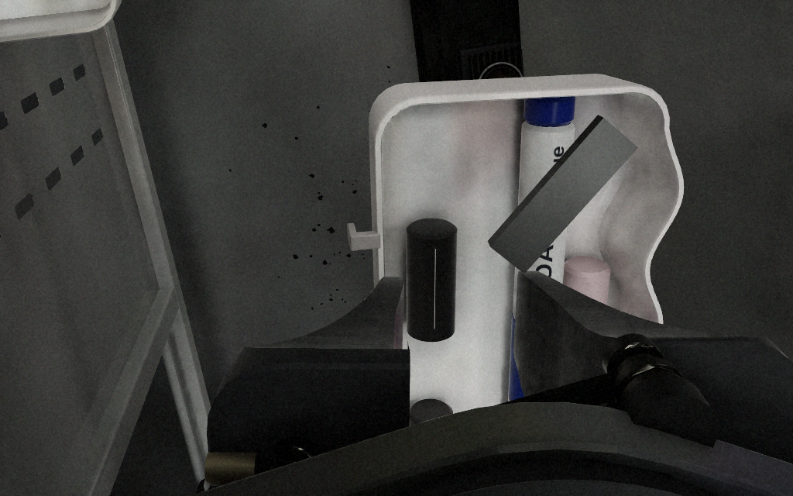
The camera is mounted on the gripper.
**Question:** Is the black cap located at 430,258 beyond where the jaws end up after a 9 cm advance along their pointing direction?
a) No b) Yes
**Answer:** a) No

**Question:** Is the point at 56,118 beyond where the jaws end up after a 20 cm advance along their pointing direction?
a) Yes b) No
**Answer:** a) Yes

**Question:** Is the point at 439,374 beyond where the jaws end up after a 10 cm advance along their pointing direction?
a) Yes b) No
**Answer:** b) No

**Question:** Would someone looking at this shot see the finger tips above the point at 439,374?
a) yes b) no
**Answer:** a) yes

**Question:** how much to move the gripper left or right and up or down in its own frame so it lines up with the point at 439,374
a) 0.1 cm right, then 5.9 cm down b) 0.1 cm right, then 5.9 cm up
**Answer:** a) 0.1 cm right, then 5.9 cm down

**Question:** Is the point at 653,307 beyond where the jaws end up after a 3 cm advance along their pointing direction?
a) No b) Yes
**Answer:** b) Yes

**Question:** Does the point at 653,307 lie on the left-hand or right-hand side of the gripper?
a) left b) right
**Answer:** b) right

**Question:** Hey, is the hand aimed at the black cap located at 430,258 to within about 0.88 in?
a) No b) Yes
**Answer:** b) Yes

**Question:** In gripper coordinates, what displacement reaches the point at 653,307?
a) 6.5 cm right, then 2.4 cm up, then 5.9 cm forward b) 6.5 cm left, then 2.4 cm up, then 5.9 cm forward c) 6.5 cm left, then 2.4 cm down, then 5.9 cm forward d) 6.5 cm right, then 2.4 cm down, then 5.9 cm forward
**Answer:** d) 6.5 cm right, then 2.4 cm down, then 5.9 cm forward

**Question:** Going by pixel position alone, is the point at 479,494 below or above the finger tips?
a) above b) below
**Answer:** b) below

